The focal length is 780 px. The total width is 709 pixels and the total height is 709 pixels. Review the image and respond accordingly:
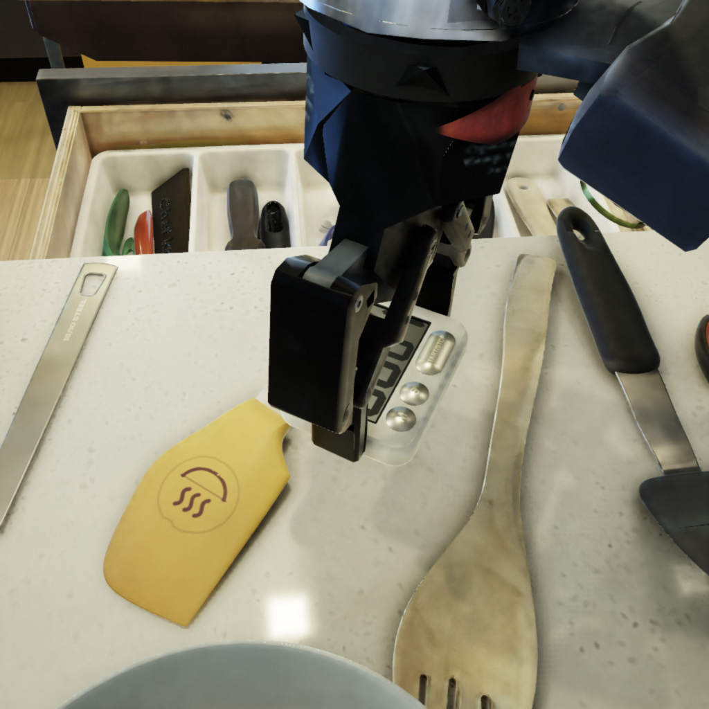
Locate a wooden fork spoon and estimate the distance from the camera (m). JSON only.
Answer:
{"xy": [482, 593], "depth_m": 0.337}

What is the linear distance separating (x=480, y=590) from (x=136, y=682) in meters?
0.150

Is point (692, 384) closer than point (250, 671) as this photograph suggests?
No

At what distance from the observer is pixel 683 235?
18.0cm

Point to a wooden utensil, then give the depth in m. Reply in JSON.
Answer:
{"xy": [532, 206], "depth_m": 0.759}

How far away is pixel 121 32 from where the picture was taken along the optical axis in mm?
828

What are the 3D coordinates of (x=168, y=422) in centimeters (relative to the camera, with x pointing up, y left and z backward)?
(-3.5, 9.6, -40.2)

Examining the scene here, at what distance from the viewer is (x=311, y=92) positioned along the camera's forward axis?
251 mm

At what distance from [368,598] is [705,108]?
0.241m

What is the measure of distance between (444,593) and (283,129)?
0.539 metres

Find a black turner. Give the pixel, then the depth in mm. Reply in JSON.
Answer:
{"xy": [598, 294], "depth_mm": 449}

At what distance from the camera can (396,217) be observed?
0.246 metres

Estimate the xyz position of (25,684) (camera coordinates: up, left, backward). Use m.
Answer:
(-0.133, 0.132, -0.314)

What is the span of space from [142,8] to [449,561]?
27.49 inches

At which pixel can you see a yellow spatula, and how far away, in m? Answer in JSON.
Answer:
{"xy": [210, 513], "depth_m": 0.358}

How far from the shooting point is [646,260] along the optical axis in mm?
497

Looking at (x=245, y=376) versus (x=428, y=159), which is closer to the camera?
(x=428, y=159)

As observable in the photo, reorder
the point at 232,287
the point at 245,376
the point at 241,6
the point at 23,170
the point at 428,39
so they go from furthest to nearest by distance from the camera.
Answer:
the point at 23,170, the point at 241,6, the point at 232,287, the point at 245,376, the point at 428,39

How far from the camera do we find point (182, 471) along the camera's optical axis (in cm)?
37.2

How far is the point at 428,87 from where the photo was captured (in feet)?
0.704

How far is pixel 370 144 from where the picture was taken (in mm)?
233
